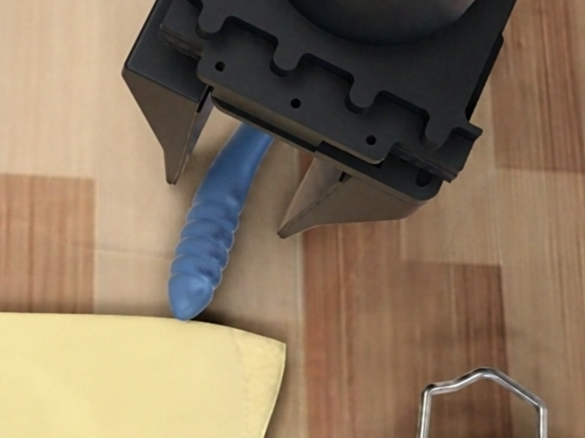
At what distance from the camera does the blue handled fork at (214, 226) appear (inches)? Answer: 20.4 inches.
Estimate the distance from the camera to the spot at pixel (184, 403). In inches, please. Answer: 20.2 inches.
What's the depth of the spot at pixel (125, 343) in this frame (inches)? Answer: 20.3 inches.
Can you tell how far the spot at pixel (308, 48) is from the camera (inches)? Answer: 17.8 inches.
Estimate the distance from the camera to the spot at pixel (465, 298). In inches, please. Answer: 21.8 inches.
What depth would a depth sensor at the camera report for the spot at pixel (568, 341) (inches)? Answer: 21.9 inches.
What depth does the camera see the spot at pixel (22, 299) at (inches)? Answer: 20.6 inches.
